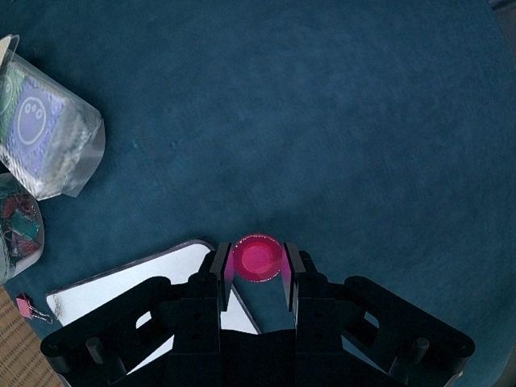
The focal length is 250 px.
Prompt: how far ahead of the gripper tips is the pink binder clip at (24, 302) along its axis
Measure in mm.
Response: Approximately 31mm.

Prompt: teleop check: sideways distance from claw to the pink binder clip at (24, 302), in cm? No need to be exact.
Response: 29cm left.

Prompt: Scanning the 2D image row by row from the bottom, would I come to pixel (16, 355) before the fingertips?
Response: Yes.

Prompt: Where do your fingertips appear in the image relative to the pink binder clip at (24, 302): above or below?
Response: Above.

